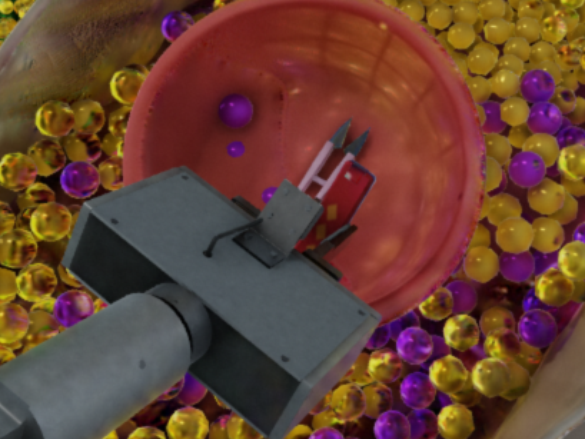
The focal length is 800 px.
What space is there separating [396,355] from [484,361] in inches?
3.42

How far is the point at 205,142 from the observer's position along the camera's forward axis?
67.4 centimetres

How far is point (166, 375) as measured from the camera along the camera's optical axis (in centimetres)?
36.8

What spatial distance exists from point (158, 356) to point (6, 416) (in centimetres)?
7.0

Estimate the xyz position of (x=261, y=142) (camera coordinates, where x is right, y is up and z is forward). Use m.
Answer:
(-0.026, 0.066, 0.682)

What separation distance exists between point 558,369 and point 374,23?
0.30 meters

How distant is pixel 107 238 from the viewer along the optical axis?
1.365 ft

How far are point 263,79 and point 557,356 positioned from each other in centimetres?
33.2

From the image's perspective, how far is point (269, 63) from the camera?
0.68 metres

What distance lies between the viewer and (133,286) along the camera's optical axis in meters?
0.42

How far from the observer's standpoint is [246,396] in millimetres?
400

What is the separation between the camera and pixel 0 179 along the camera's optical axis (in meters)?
0.62

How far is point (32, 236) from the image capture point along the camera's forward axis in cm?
61.9

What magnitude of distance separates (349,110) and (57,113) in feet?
0.79

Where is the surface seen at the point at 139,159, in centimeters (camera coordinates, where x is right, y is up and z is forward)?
(-10.9, 4.4, 58.0)

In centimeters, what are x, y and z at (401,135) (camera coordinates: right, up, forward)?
(9.4, 7.3, 67.6)

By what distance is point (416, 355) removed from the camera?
2.088 feet
